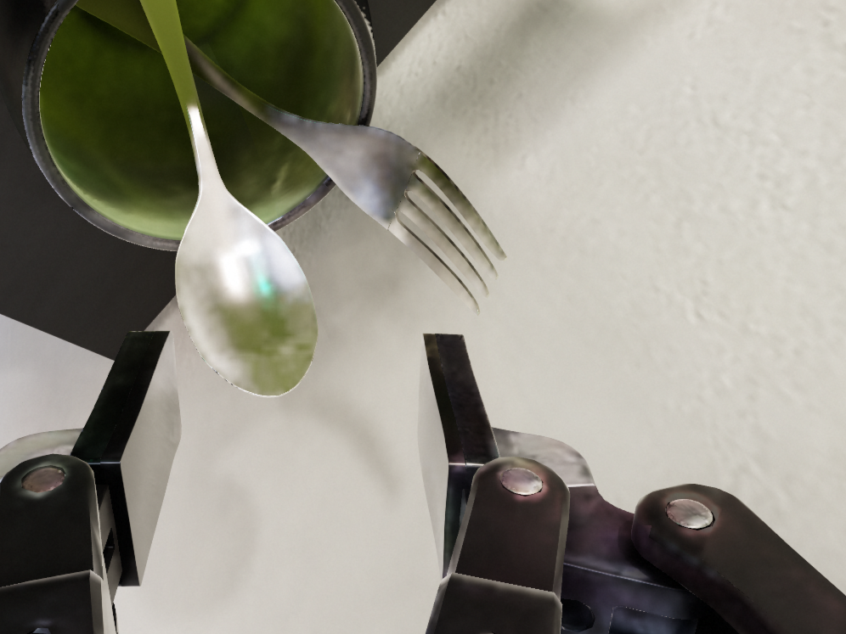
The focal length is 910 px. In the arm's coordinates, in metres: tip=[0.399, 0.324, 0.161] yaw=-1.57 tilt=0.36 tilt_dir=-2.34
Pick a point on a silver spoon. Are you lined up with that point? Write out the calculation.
Silver spoon: at (247, 266)
Where the gripper would land: (183, 36)
Error right in the image ≈ 0.005 m
Error up in the image ≈ -0.041 m
Image right, in the arm's axes = (cos(yaw), sin(yaw)) = (cos(-1.57), sin(-1.57)) = (0.001, -1.000)
Image up, in the arm's axes = (-sin(yaw), cos(yaw)) = (1.000, 0.001)
Move = error right × image right + error up × image up = 0.005 × (0.001, -1.000) + (-0.041) × (1.000, 0.001) = (-0.041, -0.005) m
New position = tip + move = (0.399, 0.324) + (-0.041, -0.005) = (0.358, 0.319) m
Distance to move = √((-0.041)² + (-0.005)²) = 0.041 m
Lined up (within 0.02 m)? 0.041 ≥ 0.02, so no
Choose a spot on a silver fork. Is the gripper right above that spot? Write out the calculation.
Silver fork: at (374, 172)
Where the gripper would land: (183, 36)
Error right in the image ≈ 0.041 m
Error up in the image ≈ -0.017 m
Image right, in the arm's axes = (cos(yaw), sin(yaw)) = (cos(-1.57), sin(-1.57)) = (0.001, -1.000)
Image up, in the arm's axes = (-sin(yaw), cos(yaw)) = (1.000, 0.001)
Move = error right × image right + error up × image up = 0.041 × (0.001, -1.000) + (-0.017) × (1.000, 0.001) = (-0.017, -0.041) m
New position = tip + move = (0.399, 0.324) + (-0.017, -0.041) = (0.382, 0.283) m
Distance to move = √((-0.017)² + (-0.041)²) = 0.044 m
Lined up (within 0.02 m)? 0.044 ≥ 0.02, so no
